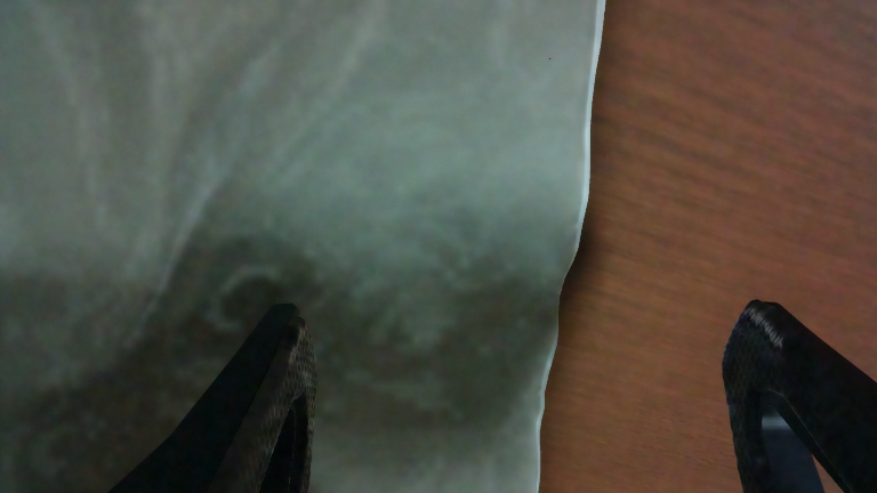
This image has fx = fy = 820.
- lateral offset of the surface at (307,321) from the gripper fingers? Tell me briefly.
- Something like 3.7cm left.
- Distance of the surface at (547,208) from the gripper fingertips? Tell me briefly.
- 2.9cm away.
- fingertips—the surface at (220,234) distance? Tell me briefly.
- 5.5cm, roughly.
- How far must I push the gripper forward so the fingertips line up with the surface at (307,321)? Tell me briefly.
- The surface at (307,321): 2.7cm.
